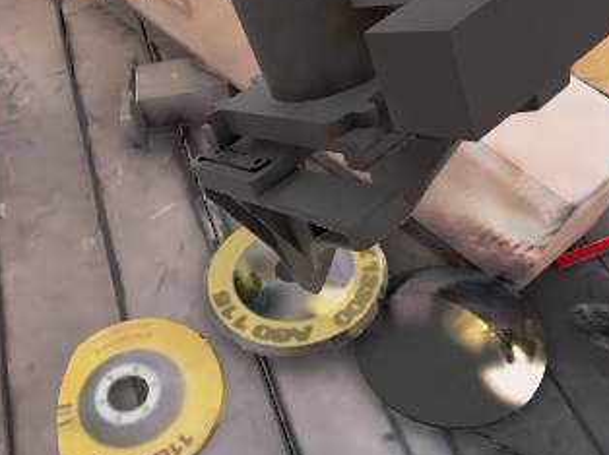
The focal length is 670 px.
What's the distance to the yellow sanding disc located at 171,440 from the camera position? about 34.3 cm
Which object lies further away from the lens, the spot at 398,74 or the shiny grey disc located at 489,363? the shiny grey disc located at 489,363
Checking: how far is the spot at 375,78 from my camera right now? about 22.0 cm
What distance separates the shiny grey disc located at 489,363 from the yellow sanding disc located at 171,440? about 17.3 cm
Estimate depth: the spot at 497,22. about 14.3 cm
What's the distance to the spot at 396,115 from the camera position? about 16.3 cm
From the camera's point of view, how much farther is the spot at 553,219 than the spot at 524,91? about 18.2 cm
